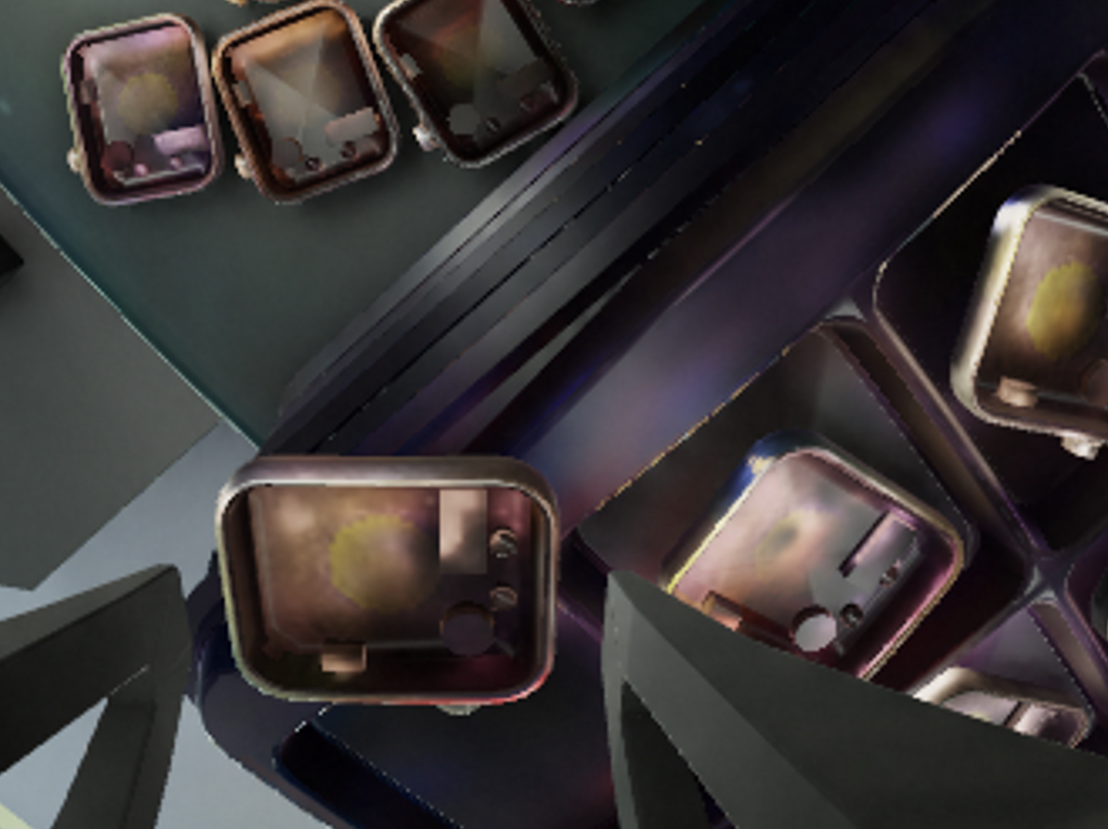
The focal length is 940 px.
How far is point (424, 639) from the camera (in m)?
0.131
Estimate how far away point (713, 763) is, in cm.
6.3
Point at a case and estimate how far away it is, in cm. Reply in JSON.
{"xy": [471, 565], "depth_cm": 12.3}
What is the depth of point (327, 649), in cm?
12.8
